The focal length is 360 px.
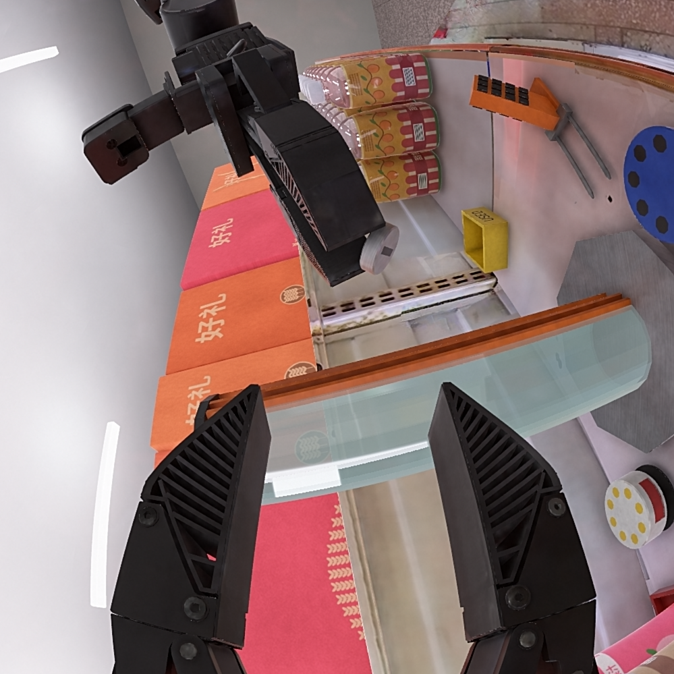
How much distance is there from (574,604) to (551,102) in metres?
0.304

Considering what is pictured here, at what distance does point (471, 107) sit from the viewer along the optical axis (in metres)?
0.333

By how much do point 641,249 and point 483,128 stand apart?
0.819ft

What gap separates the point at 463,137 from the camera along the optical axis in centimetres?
38.5

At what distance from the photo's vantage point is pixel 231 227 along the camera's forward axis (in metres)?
0.804

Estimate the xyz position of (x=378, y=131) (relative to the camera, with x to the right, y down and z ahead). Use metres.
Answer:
(0.057, -0.286, 0.436)

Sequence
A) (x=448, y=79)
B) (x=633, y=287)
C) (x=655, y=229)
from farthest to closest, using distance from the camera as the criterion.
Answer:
(x=448, y=79) → (x=633, y=287) → (x=655, y=229)

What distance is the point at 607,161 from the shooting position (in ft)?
0.571

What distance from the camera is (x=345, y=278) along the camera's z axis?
15.8cm

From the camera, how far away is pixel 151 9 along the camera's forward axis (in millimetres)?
303

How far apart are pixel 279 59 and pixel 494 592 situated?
25.0cm

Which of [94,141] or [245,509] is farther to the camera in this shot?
[94,141]

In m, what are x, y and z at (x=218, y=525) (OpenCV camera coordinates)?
(-0.026, 0.042, 0.068)

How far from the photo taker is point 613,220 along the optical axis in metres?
0.190

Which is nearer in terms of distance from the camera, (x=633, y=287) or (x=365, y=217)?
(x=365, y=217)

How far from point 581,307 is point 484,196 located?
257 mm

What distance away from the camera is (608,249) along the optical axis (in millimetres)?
188
